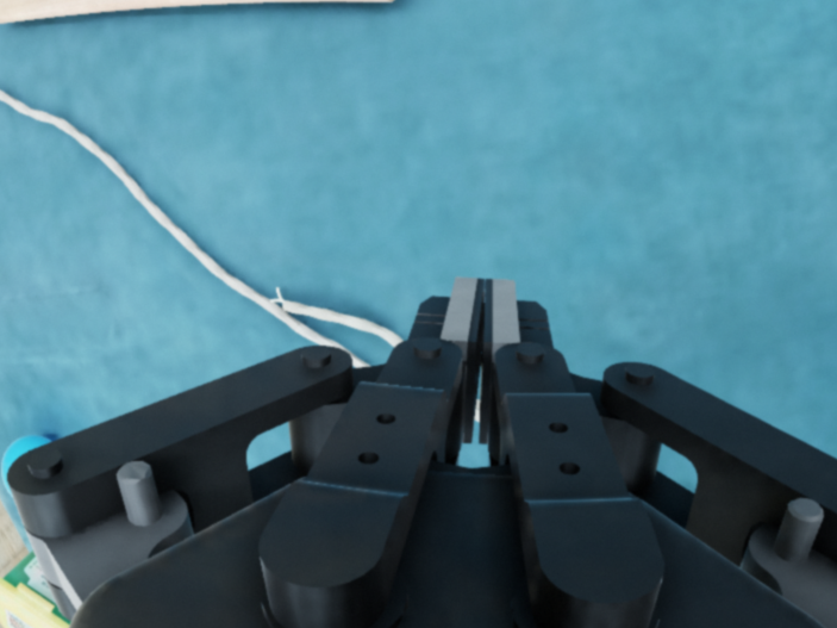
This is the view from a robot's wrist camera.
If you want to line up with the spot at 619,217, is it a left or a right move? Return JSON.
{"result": "right"}
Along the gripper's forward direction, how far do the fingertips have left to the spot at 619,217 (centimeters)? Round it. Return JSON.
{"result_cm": 13}
